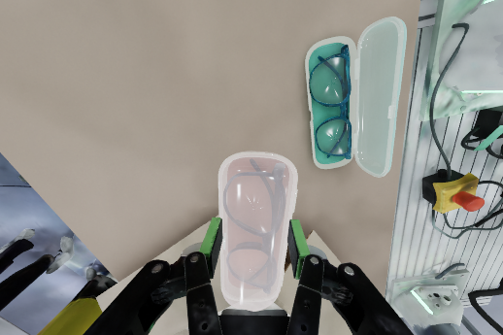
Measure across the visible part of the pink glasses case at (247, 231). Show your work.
Real size ≈ 5.4 cm
Edges: (222, 231), (288, 231)
Apparent size = 288 - 222 = 66 px
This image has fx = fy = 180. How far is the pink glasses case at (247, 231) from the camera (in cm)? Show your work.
Depth = focal length × real size / apparent size = 180 × 5.4 / 66 = 14.7 cm
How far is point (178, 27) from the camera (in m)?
0.211
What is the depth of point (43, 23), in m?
0.206
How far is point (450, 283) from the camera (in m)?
0.653
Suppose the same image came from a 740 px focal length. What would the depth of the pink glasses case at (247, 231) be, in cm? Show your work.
Depth = focal length × real size / apparent size = 740 × 5.4 / 66 = 60.5 cm
